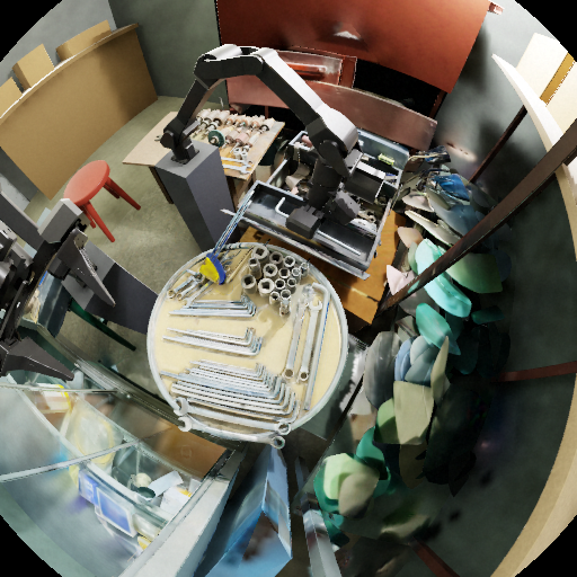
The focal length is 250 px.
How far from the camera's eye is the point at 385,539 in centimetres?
46.8

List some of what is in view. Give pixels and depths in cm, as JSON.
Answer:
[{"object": "round tool platform", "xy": [162, 355], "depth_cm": 45.0}, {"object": "large spanner", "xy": [241, 420], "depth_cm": 40.6}]

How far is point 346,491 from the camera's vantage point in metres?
0.425

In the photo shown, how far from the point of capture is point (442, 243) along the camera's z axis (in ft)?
2.412

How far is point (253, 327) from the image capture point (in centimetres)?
47.6

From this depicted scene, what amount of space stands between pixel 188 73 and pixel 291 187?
1.782 meters

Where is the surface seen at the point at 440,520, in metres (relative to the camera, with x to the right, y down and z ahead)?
(0.495, 0.756, 0.465)

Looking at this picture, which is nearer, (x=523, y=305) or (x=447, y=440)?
(x=447, y=440)

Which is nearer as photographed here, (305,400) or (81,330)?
(305,400)

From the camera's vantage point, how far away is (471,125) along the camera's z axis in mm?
878

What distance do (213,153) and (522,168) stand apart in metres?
1.541

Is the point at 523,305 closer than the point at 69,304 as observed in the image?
No

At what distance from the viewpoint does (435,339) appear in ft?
1.773

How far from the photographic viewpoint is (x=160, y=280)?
1109mm

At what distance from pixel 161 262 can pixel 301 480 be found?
111.6 cm

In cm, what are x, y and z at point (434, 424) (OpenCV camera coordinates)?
(32.2, 29.9, 43.6)

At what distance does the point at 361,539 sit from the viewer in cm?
70.1

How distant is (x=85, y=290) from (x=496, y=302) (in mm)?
1318
